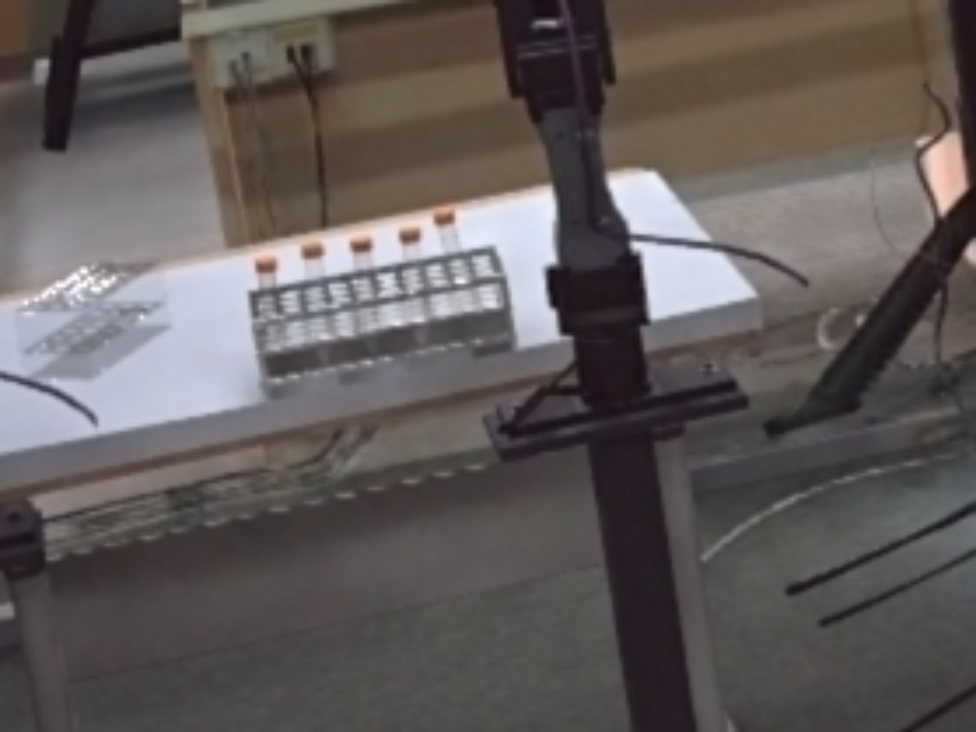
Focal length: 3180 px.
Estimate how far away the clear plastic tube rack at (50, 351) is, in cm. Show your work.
True size ≈ 17.6 cm
Opposite edges: (21, 365), (163, 278)
Size in pixels = sqrt((163 - 21)^2 + (365 - 278)^2) = 167 px
Distance = focal length * true size / size in pixels = 3180 * 17.6 / 167 = 335.1 cm
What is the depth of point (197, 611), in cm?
347.6
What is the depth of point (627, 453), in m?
2.84
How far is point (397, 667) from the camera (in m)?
4.01
